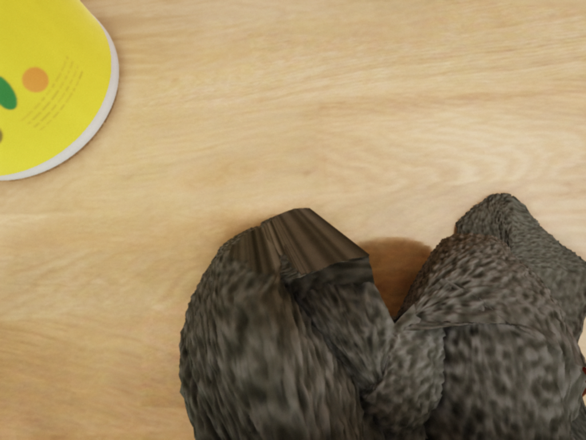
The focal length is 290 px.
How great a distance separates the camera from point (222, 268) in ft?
0.286

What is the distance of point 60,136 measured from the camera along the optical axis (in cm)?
13.4

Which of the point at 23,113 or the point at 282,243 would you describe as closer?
the point at 282,243

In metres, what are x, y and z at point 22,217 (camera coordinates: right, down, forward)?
(-0.135, -0.001, 0.143)

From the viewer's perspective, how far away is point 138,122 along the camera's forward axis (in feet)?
0.493

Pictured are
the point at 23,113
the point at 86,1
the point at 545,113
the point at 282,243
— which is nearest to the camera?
the point at 282,243

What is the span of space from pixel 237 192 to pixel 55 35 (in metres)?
0.094

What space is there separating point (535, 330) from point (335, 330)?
1.95 inches

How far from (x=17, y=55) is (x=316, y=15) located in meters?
0.135

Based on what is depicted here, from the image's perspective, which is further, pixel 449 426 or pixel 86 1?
pixel 86 1

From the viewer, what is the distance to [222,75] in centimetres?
15.3

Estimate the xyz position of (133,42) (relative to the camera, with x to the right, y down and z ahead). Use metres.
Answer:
(-0.088, -0.097, 0.159)

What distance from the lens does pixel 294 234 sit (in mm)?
91

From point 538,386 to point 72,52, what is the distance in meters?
0.195

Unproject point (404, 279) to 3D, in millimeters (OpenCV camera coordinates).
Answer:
(51, 27, 131)

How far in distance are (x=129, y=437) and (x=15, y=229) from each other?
11.2 centimetres

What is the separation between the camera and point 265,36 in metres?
0.156

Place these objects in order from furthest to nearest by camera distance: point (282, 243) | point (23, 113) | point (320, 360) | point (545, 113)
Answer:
point (545, 113) → point (23, 113) → point (282, 243) → point (320, 360)

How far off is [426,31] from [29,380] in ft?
0.842

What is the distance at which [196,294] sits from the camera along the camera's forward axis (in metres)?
0.088

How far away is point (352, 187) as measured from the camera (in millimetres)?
140

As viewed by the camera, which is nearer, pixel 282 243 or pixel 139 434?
pixel 282 243

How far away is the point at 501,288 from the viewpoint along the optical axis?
0.074m
